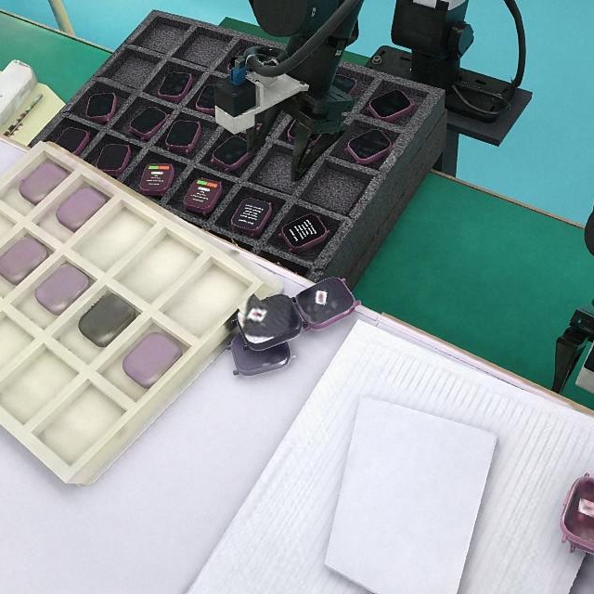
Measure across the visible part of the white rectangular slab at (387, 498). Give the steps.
Real size ≈ 9.2 cm
Endpoints: (340, 487), (476, 521)
Size in pixels = √((476 − 340)² + (521 − 487)²) = 140 px
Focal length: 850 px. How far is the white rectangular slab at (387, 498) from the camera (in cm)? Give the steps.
Distance = focal length × real size / size in pixels = 850 × 9.2 / 140 = 55.9 cm
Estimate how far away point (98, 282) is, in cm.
74.4
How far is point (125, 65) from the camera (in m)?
1.165
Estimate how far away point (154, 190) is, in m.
1.015
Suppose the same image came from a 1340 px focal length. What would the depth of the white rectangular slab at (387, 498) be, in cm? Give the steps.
Distance = focal length × real size / size in pixels = 1340 × 9.2 / 140 = 88.1 cm
